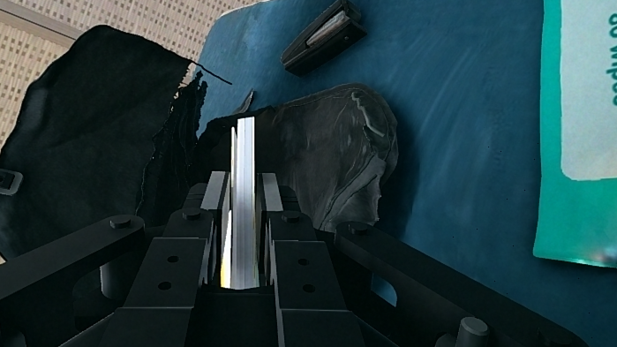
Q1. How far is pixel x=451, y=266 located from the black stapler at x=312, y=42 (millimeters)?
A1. ~314 mm.

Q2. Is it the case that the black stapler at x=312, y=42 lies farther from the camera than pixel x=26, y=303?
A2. Yep.

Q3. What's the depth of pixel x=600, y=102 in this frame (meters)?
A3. ~0.246 m.

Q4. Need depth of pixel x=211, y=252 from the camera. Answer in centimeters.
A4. ~11.3 cm.

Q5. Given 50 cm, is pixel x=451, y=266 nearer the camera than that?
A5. Yep.

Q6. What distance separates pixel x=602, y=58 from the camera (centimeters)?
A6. ~25.0 cm.

